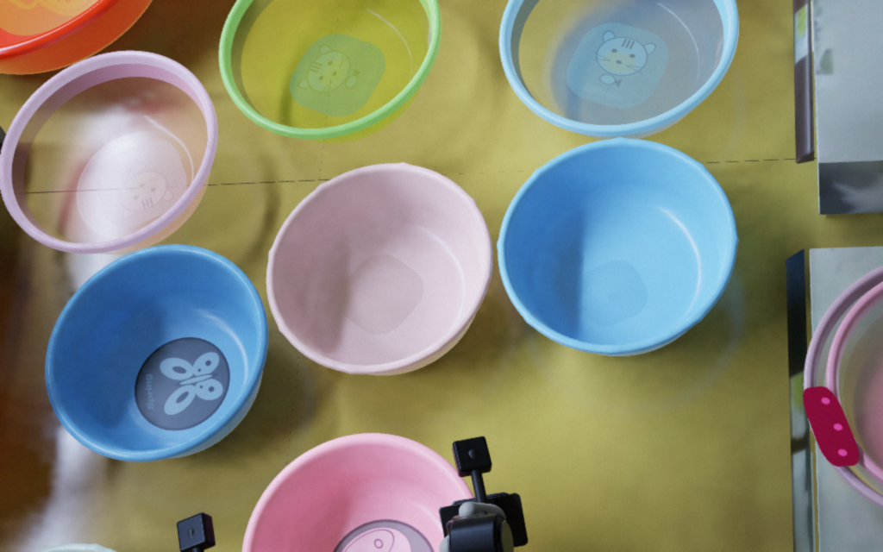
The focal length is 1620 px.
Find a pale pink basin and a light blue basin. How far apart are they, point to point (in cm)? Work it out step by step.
Pale pink basin: pixel (355, 304), depth ≈ 253.3 cm
Light blue basin: pixel (664, 240), depth ≈ 247.0 cm
Offset across the image ≈ 48.5 cm
Depth offset = 253.3 - 247.0 = 6.3 cm
Straight-line distance = √(offset across the image² + depth offset²) = √(48.5² + 6.3²) = 48.9 cm
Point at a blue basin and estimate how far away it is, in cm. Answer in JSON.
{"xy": [201, 364], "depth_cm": 254.5}
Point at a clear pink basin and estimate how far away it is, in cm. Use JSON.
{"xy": [95, 130], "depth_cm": 277.6}
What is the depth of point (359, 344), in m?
2.50
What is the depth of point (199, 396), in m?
2.52
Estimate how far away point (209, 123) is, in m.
2.59
